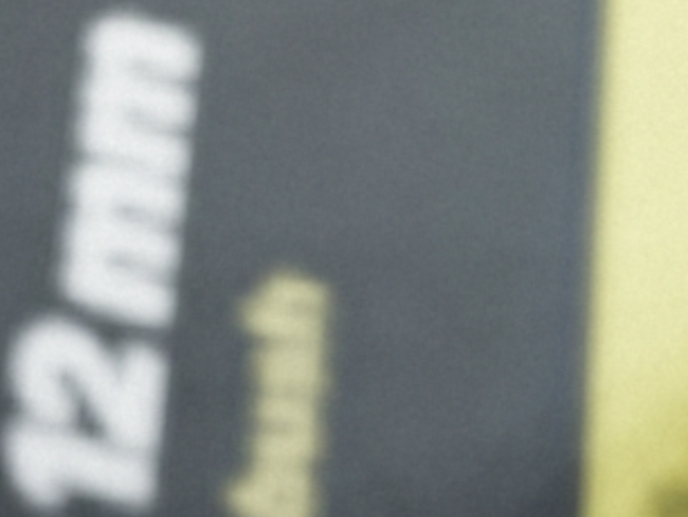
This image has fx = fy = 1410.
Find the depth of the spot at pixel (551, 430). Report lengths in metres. 0.073 m
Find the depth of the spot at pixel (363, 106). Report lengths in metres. 0.076 m
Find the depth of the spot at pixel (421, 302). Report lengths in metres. 0.074 m
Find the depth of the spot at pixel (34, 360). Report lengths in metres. 0.075 m
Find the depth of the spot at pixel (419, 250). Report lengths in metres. 0.074 m
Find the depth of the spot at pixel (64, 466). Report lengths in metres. 0.074 m
